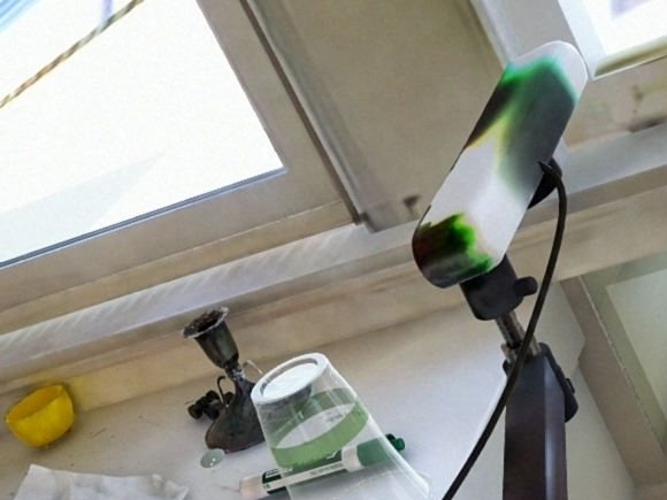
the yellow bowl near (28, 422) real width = 0.06 meters.
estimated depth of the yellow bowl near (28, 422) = 1.44 meters.
